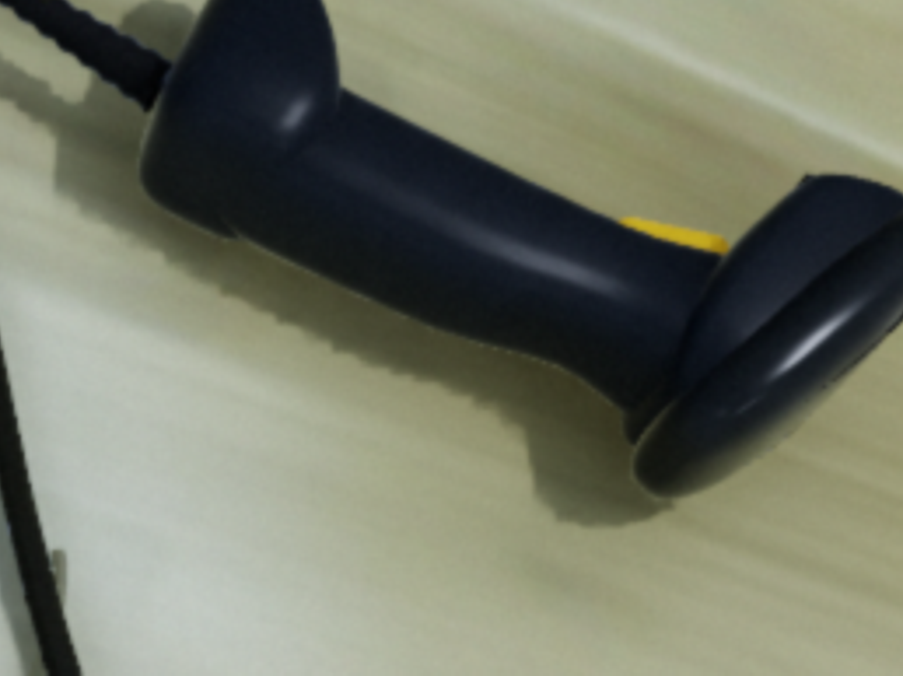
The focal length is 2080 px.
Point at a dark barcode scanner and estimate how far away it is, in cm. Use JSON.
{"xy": [327, 173], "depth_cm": 40.9}
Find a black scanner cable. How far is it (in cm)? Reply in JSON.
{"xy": [57, 653], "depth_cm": 35.4}
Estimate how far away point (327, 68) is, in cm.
41.7
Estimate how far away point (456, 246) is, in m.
0.413
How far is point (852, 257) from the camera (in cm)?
43.4
